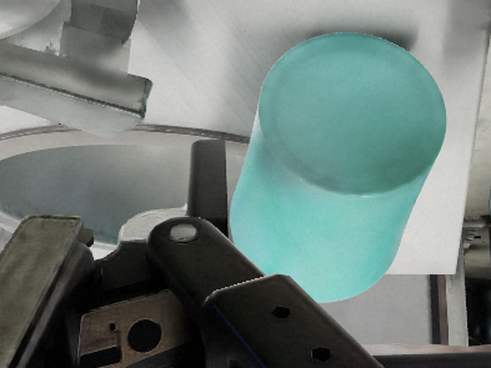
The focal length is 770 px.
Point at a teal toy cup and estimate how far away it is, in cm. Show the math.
Position in the image: (344, 203)
Endpoints: (252, 129), (417, 198)
Size in the image = √((417 - 252)² + (198 - 129)²) = 179 px
Physical size ≈ 3.8 cm
Depth = focal length · physical size / size in the image = 770 · 3.8 / 179 = 16.3 cm
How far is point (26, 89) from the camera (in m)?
0.15
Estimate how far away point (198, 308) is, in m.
0.10
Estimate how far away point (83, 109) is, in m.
0.15
